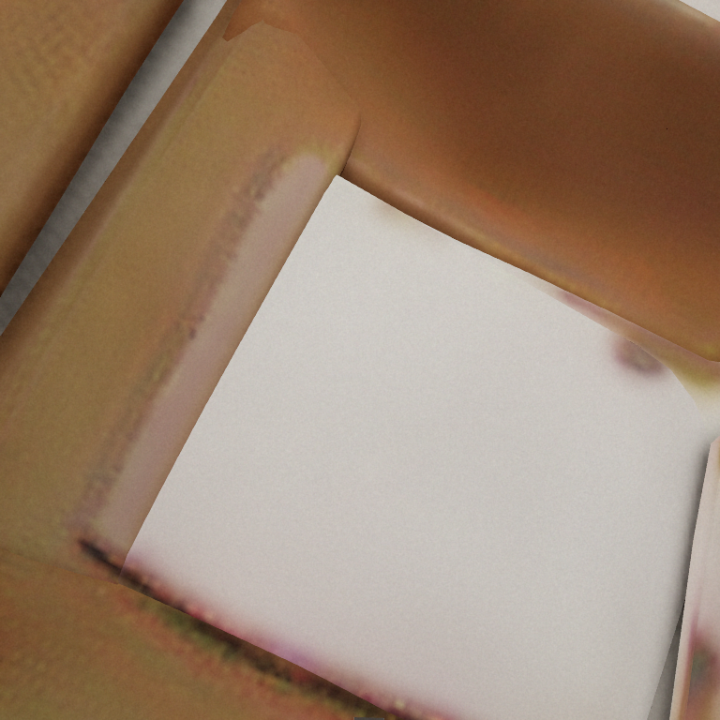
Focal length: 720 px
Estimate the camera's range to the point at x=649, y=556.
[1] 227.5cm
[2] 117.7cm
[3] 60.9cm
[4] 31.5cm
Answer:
4
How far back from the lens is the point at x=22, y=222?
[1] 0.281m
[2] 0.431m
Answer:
1
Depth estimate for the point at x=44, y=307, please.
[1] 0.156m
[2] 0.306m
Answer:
2
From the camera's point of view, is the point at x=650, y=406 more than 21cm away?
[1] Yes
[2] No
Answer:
1
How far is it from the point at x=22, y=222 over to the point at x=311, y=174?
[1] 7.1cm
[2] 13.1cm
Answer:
2
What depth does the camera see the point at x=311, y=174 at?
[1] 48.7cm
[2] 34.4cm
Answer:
2
